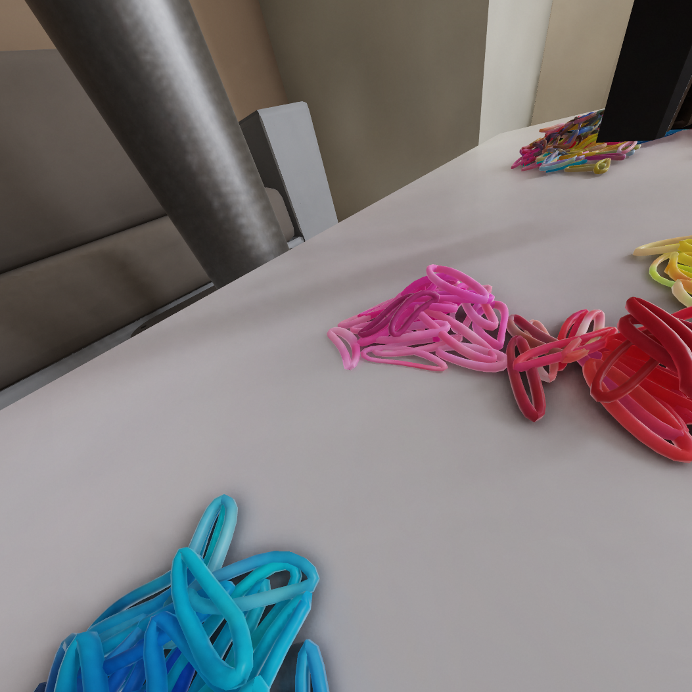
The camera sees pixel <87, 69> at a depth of 31.3 cm.
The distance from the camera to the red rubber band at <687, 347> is 3.9 cm.
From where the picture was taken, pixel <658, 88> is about 9.2 cm away.
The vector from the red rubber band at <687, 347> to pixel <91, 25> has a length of 49.5 cm.
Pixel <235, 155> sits 37.9 cm from the camera.
